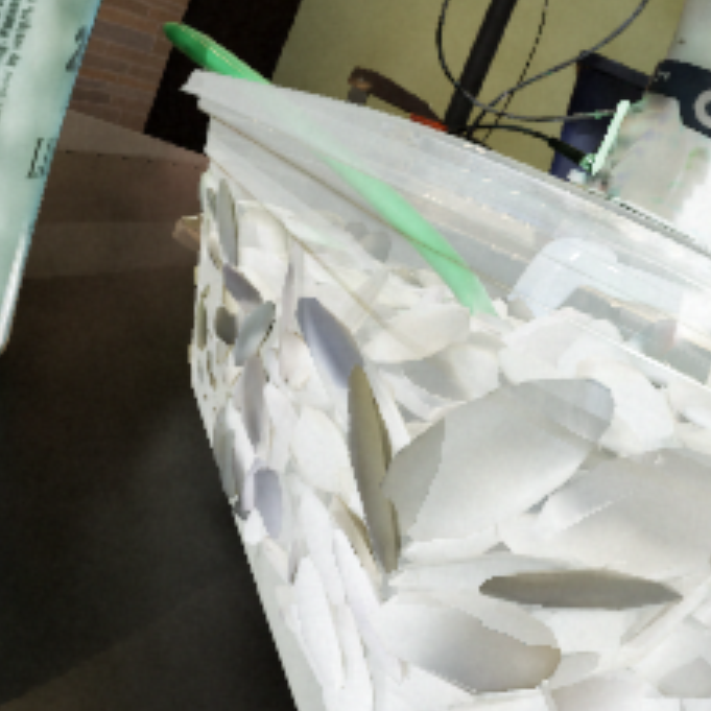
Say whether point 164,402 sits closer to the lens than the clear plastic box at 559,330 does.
no
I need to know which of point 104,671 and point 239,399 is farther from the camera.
point 239,399
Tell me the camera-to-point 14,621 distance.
roughly 9.6 cm
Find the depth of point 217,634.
roughly 11.0 cm
